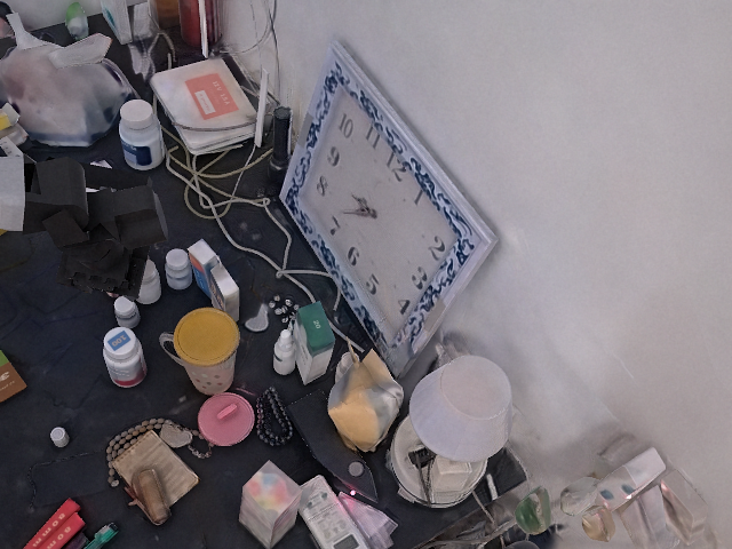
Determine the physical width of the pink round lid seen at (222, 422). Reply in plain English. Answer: The physical width of the pink round lid seen at (222, 422) comes out to 7.5 centimeters.
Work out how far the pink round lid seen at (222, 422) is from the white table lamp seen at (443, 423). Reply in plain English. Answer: distance from the pink round lid seen at (222, 422) to the white table lamp seen at (443, 423) is roughly 32.4 centimeters
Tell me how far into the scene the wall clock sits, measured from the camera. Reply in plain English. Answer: From the lens, the wall clock is about 110.2 centimeters away.
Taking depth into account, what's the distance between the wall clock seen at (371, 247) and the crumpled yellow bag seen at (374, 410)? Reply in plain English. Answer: As the crow flies, the wall clock seen at (371, 247) to the crumpled yellow bag seen at (374, 410) is 24.8 centimeters.
